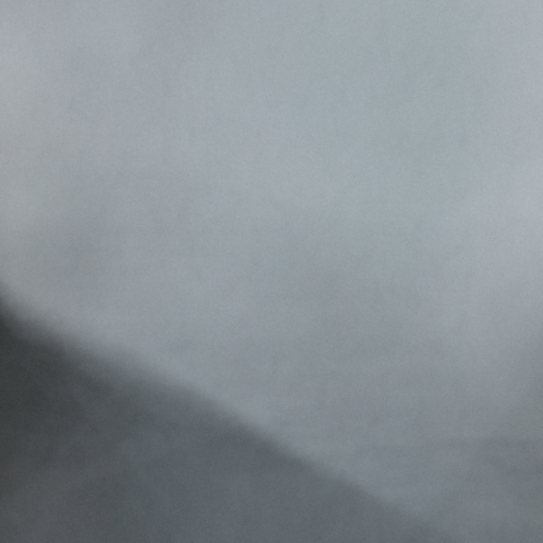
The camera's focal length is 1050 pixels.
Query: What's the camera depth reading for the spot at pixel (x=438, y=60)?
A. 0.05 metres B. 0.09 metres
Result: B.
Query: For this image, determine the depth of the spot at pixel (x=57, y=275).
A. 0.06 metres B. 0.10 metres
Result: B.
Query: distance camera the spot at pixel (x=339, y=526)
A. 0.06 metres B. 0.10 metres
Result: B.
Query: how about the spot at pixel (x=480, y=455), is it farther than 0.05 metres from the camera
A. No B. Yes
Result: B.
Query: Find out if the spot at pixel (x=84, y=434) is farther than 0.06 metres from the camera
A. No B. Yes
Result: B.
